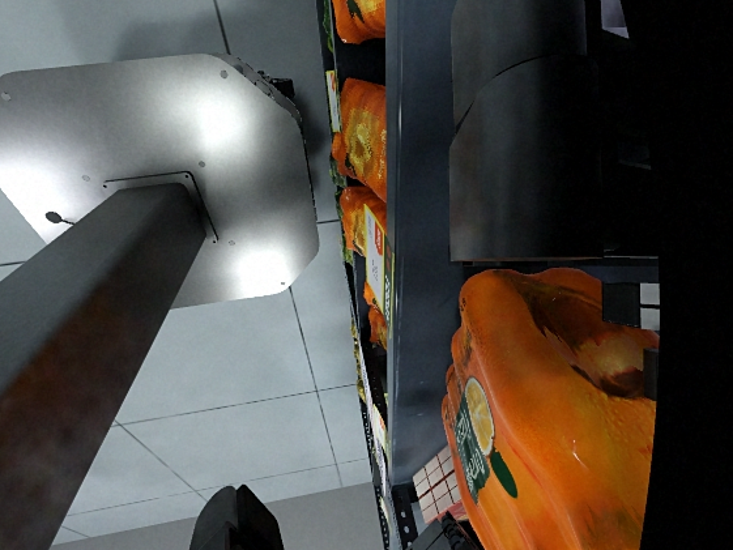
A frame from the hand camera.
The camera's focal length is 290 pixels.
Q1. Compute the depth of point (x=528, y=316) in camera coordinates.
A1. About 0.196 m

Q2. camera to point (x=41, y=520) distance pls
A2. About 0.250 m

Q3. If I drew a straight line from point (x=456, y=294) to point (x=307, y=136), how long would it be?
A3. About 0.861 m

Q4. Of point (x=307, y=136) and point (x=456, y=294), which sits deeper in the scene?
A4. Point (x=307, y=136)

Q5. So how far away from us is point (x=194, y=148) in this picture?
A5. About 0.541 m

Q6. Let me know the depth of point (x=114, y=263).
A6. About 0.362 m

